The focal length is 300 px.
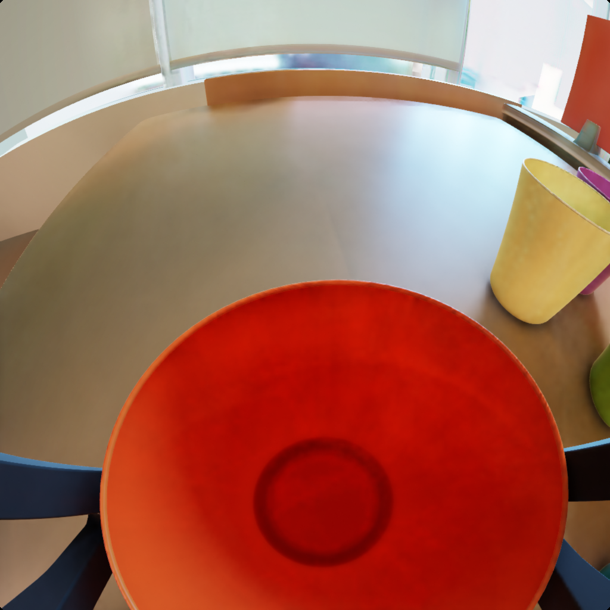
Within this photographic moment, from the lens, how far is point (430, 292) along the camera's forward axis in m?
0.171

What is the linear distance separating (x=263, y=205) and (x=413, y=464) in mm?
212

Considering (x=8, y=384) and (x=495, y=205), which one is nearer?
(x=8, y=384)

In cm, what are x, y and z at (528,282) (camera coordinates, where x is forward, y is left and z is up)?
(13.3, -12.6, 1.3)

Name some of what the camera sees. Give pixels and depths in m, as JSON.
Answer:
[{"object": "pale yellow plastic cup", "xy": [535, 258], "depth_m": 0.122}]

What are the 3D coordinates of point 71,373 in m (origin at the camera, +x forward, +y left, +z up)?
(0.133, 0.138, -0.041)

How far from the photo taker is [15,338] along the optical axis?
0.147m

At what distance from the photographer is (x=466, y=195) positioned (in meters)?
0.255

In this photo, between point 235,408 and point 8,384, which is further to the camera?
point 8,384

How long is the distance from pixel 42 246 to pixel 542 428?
373mm

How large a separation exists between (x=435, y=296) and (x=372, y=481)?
114 millimetres

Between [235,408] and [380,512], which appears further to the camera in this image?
[380,512]

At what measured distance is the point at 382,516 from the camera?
0.095 m

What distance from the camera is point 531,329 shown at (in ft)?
0.497

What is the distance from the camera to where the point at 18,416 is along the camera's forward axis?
0.364 ft

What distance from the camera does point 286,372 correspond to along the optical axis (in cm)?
7.8

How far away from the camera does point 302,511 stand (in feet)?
0.319

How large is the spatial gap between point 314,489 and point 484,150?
0.496 meters
